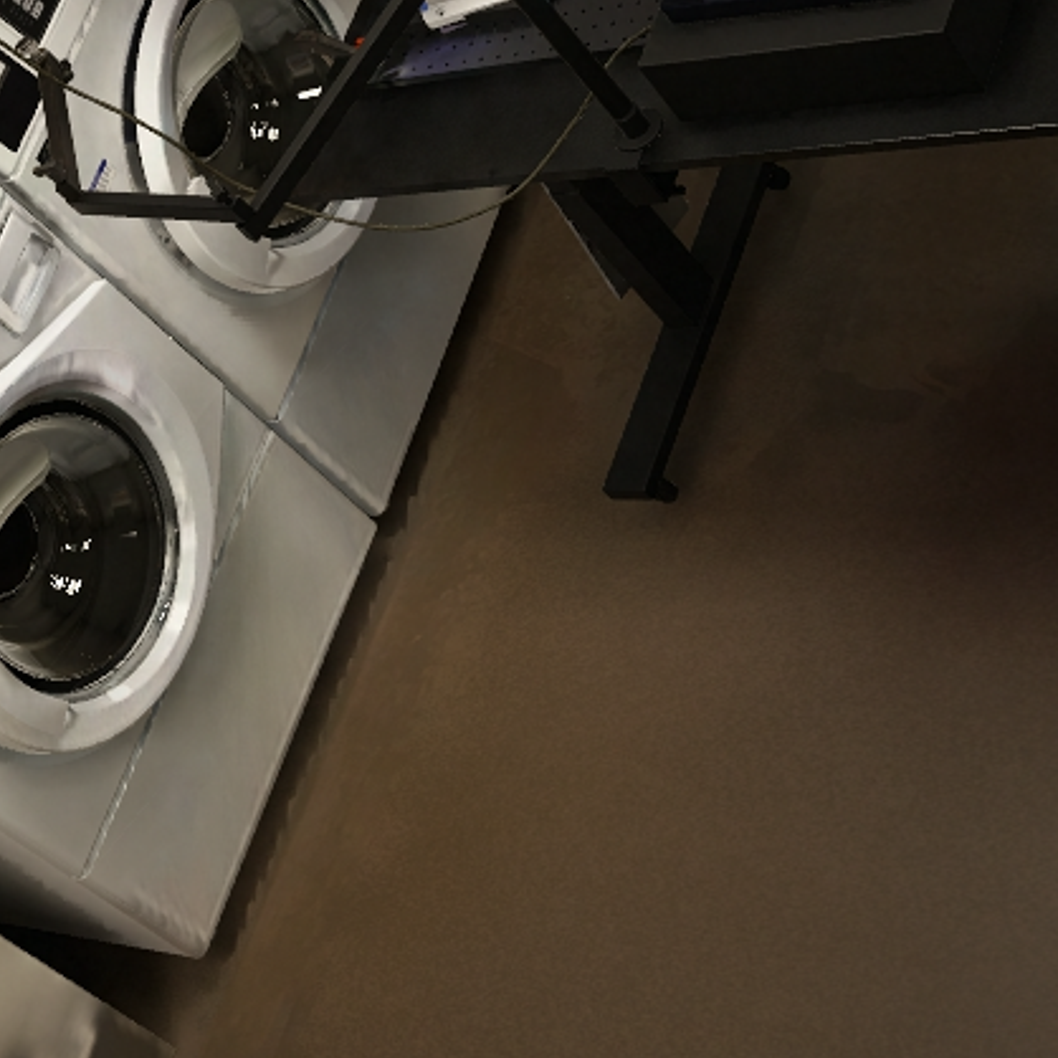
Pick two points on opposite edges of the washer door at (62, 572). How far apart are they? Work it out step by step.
Real size ≈ 58.5 cm
Endpoints: (49, 754), (83, 291)
Apparent size = √((83 - 49)² + (754 - 291)²) = 464 px
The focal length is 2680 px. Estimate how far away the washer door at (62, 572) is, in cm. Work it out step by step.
Distance from the camera = focal length × real size / apparent size = 2680 × 58.5 / 464 = 337.9 cm
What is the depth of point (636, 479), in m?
3.566
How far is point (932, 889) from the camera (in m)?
3.068
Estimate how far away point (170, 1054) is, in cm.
363.4
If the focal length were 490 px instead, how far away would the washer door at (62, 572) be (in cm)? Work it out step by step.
Distance from the camera = focal length × real size / apparent size = 490 × 58.5 / 464 = 61.8 cm
